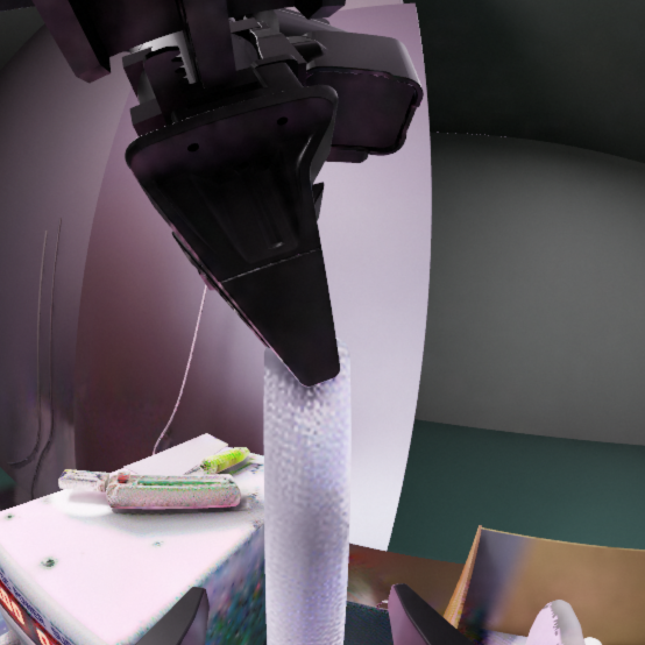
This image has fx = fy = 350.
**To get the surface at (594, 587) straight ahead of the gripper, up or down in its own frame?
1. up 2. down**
2

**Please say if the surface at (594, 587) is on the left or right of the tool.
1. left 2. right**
2

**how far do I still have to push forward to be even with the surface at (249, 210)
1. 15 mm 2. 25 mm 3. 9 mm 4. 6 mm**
2

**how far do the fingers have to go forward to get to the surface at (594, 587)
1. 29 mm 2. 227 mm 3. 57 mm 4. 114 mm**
3

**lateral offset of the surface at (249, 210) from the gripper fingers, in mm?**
14 mm to the left

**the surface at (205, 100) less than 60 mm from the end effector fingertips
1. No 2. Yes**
1

